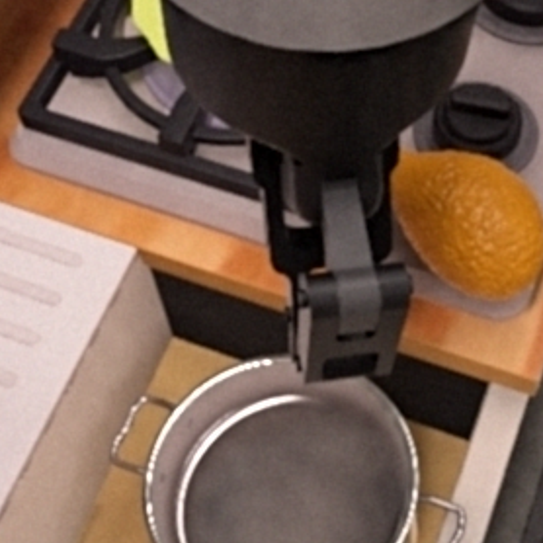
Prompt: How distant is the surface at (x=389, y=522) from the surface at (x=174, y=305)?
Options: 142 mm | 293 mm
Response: 142 mm

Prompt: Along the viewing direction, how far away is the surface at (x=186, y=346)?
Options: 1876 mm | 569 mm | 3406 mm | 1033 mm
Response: 569 mm

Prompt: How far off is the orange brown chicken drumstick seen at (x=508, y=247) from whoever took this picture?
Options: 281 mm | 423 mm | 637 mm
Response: 423 mm

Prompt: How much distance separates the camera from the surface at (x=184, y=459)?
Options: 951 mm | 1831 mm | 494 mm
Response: 494 mm

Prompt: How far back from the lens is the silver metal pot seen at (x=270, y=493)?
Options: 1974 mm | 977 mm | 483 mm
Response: 483 mm

